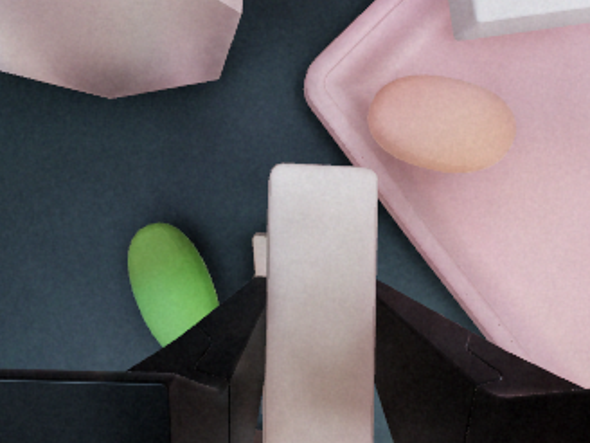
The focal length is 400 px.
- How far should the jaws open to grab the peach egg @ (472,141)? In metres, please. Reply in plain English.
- Probably around 0.036 m.
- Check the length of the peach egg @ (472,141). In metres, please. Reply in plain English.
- My estimate is 0.057 m.
